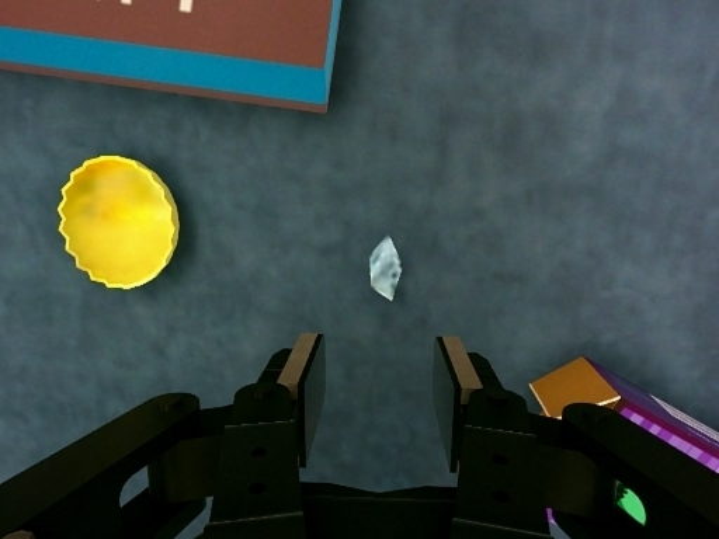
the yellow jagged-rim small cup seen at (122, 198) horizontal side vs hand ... left
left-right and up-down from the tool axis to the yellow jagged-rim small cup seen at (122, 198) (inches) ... left by 4.2 and up by 1.8
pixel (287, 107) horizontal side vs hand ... left
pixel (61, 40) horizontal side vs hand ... left
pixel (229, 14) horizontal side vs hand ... left
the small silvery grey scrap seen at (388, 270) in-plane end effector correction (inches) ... right by 0.1 and up by 0.6
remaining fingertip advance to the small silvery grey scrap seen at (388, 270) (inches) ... 2.6
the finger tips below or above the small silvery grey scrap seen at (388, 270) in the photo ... below
